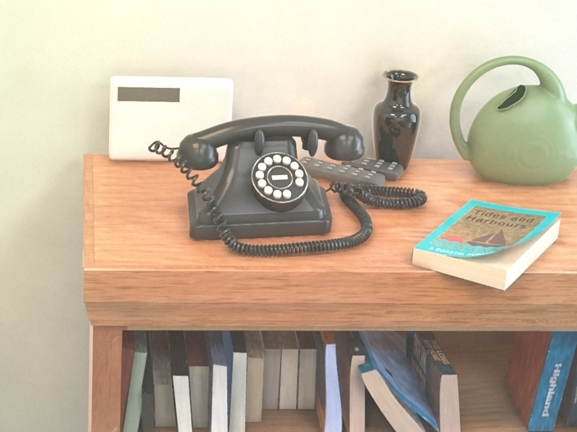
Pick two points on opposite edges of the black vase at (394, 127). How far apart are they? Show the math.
Actual size ~ 13.8 cm
Edges: (387, 161), (406, 70)
Size in the image = sqrt((406 - 387)**2 + (161 - 70)**2) = 93 px
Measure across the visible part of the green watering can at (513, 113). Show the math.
Actual size ~ 19.1 cm
Edges: (513, 55), (513, 185)
Size in the image = 185 - 55 = 130 px
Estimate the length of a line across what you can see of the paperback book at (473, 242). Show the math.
Actual size ~ 15.8 cm
Edges: (427, 236), (542, 253)
Size in the image = sqrt((542 - 427)**2 + (253 - 236)**2) = 116 px
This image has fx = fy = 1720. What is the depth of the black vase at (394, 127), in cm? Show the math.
Distance from the camera = focal length * actual size / size in the image = 1720 * 13.8 / 93 = 255.2 cm
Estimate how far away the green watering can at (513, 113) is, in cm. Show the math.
Distance from the camera = focal length * actual size / size in the image = 1720 * 19.1 / 130 = 252.7 cm
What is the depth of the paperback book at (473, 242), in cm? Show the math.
Distance from the camera = focal length * actual size / size in the image = 1720 * 15.8 / 116 = 234.3 cm
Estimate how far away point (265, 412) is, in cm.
251.0
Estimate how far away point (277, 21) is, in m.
2.542
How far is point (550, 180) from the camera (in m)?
2.528
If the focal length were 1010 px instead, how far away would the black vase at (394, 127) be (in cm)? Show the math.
Distance from the camera = focal length * actual size / size in the image = 1010 * 13.8 / 93 = 149.9 cm
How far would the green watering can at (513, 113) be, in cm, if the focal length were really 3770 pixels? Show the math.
Distance from the camera = focal length * actual size / size in the image = 3770 * 19.1 / 130 = 553.9 cm
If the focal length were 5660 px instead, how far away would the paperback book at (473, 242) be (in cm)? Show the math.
Distance from the camera = focal length * actual size / size in the image = 5660 * 15.8 / 116 = 770.9 cm
